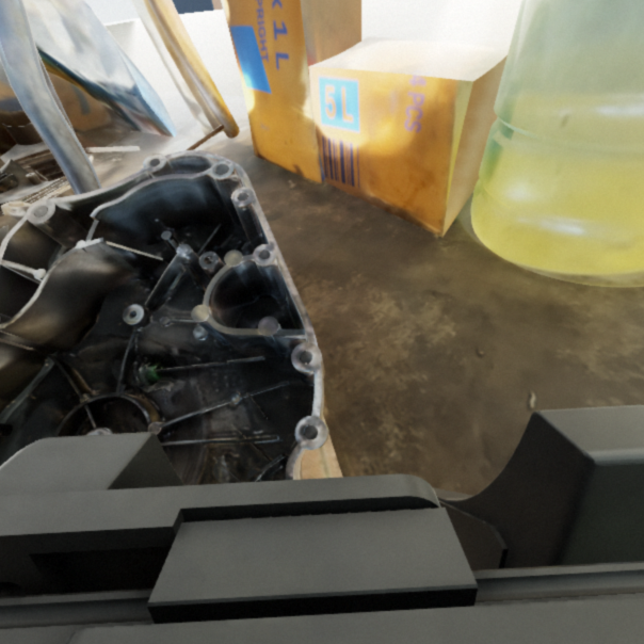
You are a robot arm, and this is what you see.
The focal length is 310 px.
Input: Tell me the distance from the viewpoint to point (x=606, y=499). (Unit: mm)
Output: I'd estimate 41 mm.
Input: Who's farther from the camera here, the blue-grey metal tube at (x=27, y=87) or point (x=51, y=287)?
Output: The blue-grey metal tube at (x=27, y=87) sits farther back.
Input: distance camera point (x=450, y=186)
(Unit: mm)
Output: It's about 481 mm away.
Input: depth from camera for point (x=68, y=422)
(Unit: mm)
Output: Around 288 mm.
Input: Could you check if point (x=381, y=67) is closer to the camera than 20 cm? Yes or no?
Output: no
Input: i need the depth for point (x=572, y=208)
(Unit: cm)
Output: It's roughly 37.1 cm from the lens.
